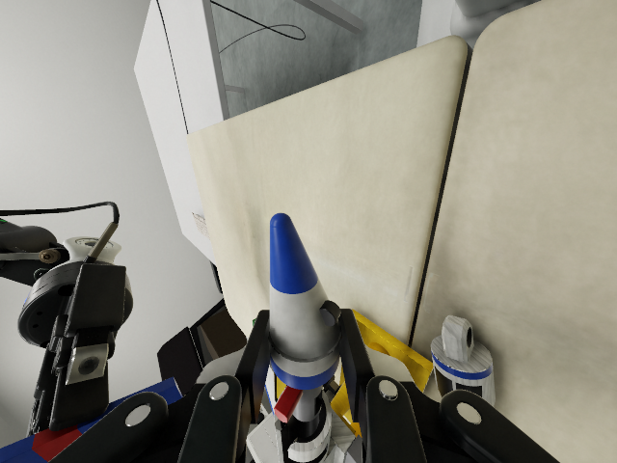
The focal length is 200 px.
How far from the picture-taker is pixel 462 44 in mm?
118

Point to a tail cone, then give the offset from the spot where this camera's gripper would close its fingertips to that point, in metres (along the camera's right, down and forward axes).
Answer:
(317,352), offset (0.005, 0.002, -0.022)

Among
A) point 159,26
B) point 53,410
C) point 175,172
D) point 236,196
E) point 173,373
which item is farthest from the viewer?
point 175,172

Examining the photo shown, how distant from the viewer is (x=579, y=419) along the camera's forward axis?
0.408 feet

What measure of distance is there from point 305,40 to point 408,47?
2.224 ft

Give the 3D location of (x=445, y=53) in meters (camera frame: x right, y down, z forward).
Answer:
(0.083, -0.107, 0.123)

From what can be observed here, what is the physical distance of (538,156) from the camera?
0.107 metres

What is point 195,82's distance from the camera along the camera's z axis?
708mm

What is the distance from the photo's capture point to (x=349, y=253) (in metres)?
0.226

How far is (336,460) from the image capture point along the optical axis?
0.468 feet

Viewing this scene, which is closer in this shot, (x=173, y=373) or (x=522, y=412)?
(x=522, y=412)

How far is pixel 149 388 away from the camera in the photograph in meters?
0.137

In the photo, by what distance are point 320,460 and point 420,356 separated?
120 millimetres

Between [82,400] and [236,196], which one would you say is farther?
[236,196]

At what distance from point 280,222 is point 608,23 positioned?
15.8 cm

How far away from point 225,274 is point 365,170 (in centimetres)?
58.2

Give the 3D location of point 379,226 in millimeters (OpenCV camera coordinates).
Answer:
(66, -5, 189)

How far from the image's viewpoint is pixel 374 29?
0.939 meters
